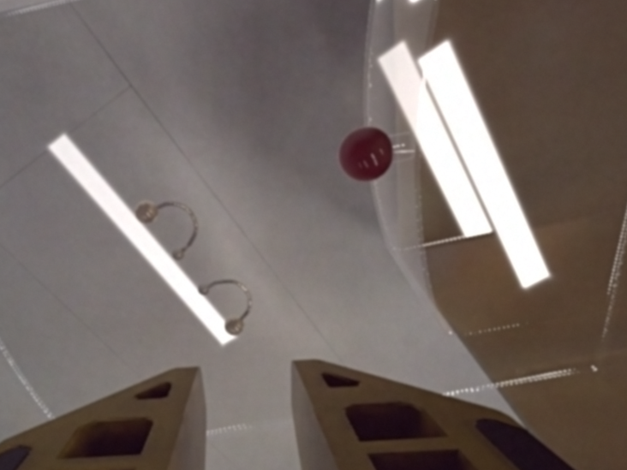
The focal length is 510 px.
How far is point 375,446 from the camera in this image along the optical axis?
0.203 feet

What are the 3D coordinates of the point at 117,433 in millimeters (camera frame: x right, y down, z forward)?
(-29, 30, 69)

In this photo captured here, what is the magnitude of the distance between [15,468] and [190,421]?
0.027m

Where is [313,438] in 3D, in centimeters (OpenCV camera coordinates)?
(0.0, 3.1, 7.3)

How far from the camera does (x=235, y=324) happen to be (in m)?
0.115

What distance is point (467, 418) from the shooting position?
0.227ft

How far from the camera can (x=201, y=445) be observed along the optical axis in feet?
0.284

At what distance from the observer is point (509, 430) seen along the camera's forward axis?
0.066 meters

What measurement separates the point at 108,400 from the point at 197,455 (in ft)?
0.061

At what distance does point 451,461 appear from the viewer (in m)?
0.062

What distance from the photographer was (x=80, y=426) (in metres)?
0.066

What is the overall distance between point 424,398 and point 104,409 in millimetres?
48

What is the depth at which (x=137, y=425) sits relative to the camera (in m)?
0.069
